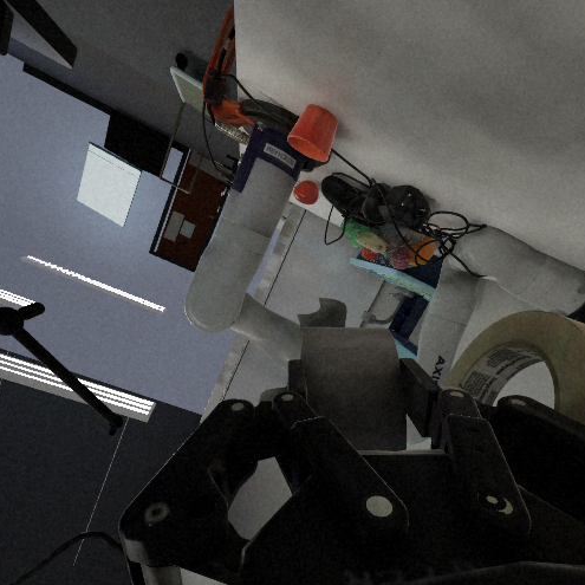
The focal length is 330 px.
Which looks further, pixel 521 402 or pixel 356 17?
pixel 356 17

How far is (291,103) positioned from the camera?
46.4 cm

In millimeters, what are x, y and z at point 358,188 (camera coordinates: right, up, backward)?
(127, 191, -698)

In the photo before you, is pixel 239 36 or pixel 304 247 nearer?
pixel 239 36

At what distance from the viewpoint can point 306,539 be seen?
6.2 cm

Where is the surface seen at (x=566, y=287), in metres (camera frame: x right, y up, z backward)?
(0.420, -0.004, -0.529)

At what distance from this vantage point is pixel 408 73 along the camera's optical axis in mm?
301

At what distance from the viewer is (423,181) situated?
50.3 centimetres

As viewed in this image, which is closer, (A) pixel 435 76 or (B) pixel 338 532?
(B) pixel 338 532

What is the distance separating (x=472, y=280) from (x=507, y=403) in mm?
539

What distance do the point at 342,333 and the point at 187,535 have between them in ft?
0.43

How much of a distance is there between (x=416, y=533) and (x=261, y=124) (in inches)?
21.23

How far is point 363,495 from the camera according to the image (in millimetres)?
66

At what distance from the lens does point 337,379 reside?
154 millimetres

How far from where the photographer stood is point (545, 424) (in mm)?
100

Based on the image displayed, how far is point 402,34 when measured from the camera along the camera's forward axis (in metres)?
0.27

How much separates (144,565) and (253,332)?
55.4 cm
